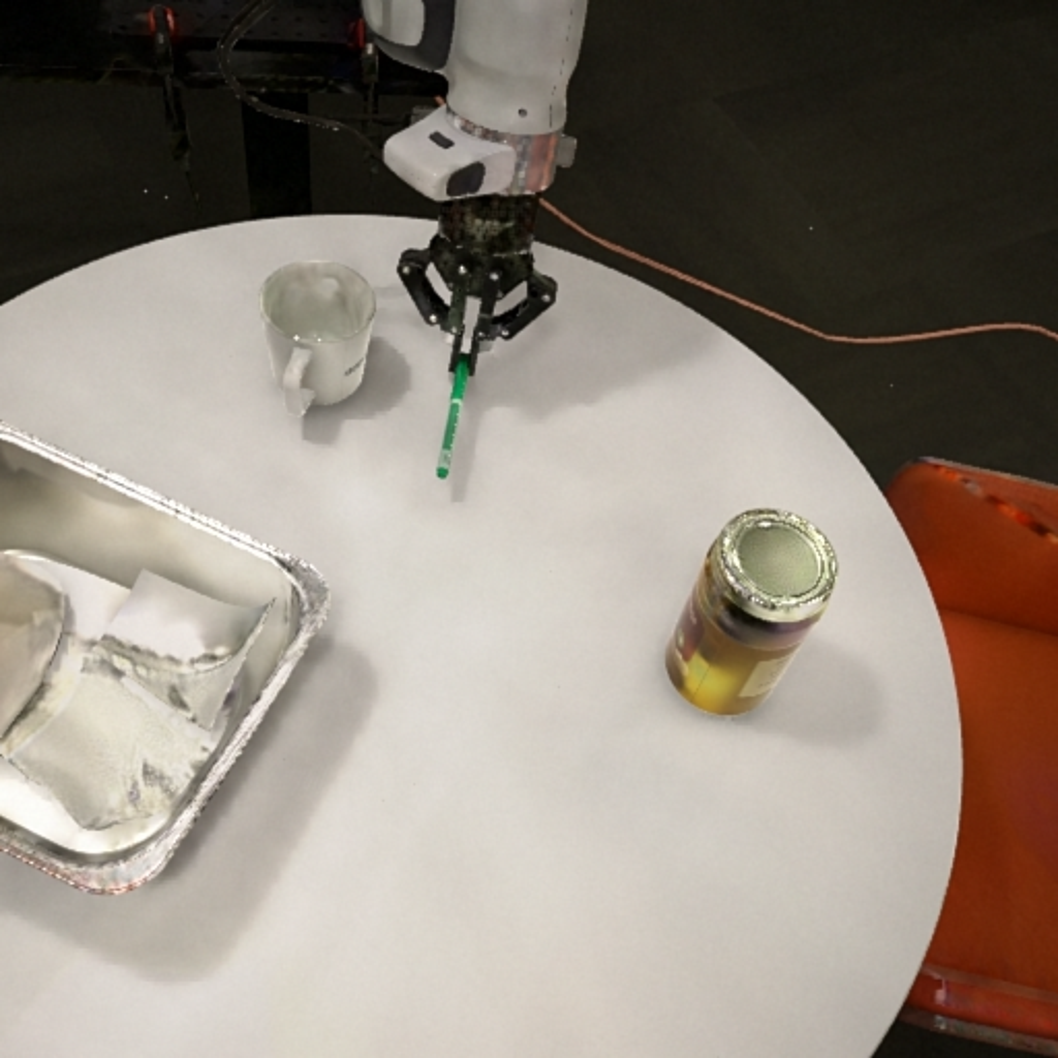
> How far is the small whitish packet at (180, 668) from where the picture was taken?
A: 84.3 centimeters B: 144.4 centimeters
A: 84.3 centimeters
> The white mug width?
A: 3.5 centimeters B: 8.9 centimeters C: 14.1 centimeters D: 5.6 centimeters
B: 8.9 centimeters
